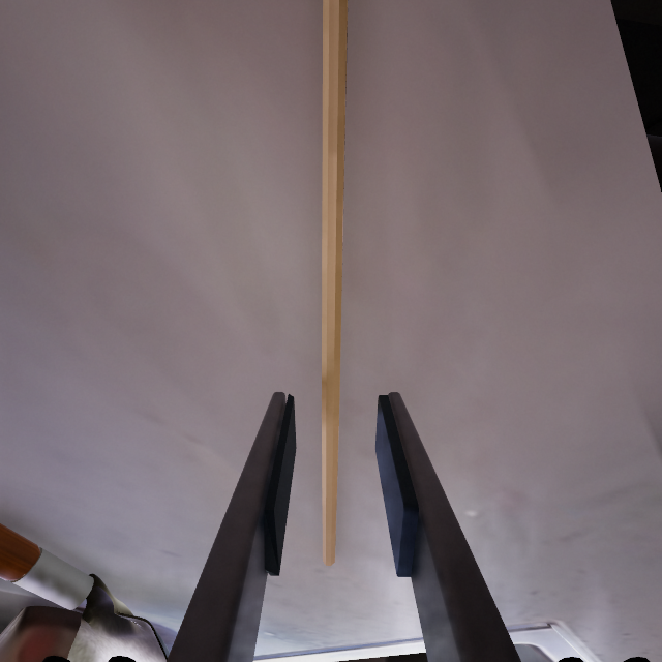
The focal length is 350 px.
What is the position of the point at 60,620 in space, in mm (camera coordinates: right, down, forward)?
(-222, 237, 290)

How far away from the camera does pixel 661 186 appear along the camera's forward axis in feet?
1.606

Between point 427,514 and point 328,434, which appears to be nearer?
point 427,514

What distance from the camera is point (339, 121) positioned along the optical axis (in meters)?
0.074

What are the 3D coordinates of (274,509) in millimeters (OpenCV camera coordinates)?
(-12, 37, 72)

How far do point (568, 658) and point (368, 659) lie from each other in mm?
663

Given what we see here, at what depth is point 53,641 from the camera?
0.912 feet

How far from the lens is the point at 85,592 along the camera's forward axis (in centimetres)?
22.9

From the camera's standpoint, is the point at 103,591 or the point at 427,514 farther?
the point at 103,591

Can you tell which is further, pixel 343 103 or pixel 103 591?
pixel 103 591

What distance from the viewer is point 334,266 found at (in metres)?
0.092

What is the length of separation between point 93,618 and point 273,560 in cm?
28.2

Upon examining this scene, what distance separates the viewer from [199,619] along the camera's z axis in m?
0.052

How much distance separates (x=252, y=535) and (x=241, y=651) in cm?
1.6

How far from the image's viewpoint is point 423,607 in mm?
68

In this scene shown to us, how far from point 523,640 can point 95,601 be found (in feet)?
0.974

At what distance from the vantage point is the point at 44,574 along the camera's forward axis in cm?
21.4

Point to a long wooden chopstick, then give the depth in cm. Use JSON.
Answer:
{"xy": [334, 200], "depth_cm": 8.3}
